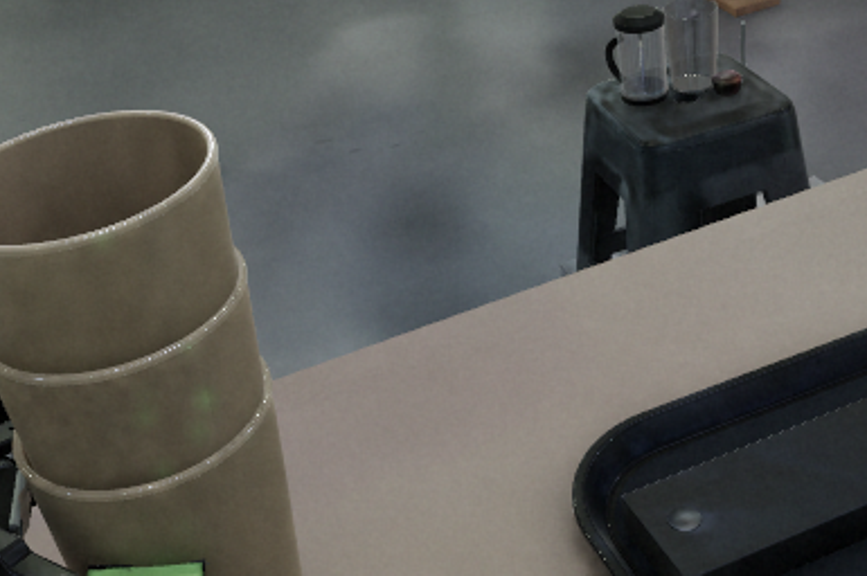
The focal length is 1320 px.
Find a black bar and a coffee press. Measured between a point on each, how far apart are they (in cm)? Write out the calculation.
Black bar: at (829, 498), depth ≈ 57.1 cm
Coffee press: at (636, 23), depth ≈ 191.1 cm
Gap in the image plane ≈ 37.4 cm
Depth gap = 191.1 - 57.1 = 134.0 cm
Straight-line distance = sqrt(gap in the image plane^2 + depth gap^2) = sqrt(37.4^2 + 134.0^2) = 139.1 cm
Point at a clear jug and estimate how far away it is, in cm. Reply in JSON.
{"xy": [696, 32], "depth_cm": 192.7}
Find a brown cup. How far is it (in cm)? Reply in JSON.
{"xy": [95, 257], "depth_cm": 37.5}
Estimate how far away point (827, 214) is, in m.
0.811
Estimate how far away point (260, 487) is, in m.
0.442
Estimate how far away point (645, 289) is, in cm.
77.1
